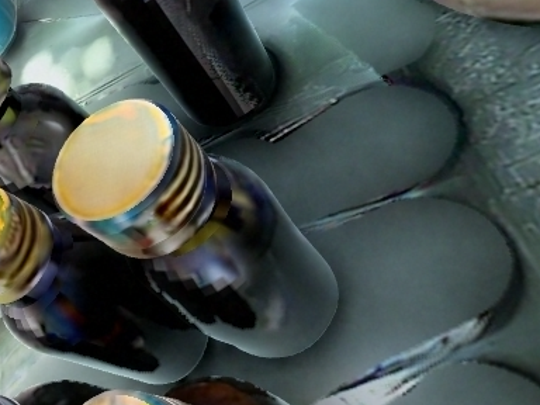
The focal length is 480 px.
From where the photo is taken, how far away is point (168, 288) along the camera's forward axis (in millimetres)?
117

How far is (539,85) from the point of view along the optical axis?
19.6cm

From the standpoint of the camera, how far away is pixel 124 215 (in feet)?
0.291

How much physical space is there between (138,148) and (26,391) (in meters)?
0.072

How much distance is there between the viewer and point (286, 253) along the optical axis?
0.132m

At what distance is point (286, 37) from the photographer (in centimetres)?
24.2

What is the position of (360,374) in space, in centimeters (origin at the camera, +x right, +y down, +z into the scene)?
(2.4, 5.4, 17.1)

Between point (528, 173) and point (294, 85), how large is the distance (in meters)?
0.092

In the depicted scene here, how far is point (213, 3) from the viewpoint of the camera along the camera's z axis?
0.176 m

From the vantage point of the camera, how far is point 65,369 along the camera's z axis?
0.656ft

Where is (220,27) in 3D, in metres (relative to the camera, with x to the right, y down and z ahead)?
(-0.021, -0.067, 0.183)

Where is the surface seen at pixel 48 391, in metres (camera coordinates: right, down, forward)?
(-0.055, 0.047, 0.112)

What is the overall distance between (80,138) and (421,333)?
0.123m

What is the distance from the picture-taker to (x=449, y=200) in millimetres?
188

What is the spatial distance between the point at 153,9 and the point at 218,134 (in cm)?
7.9

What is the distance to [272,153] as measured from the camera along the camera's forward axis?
0.216 m
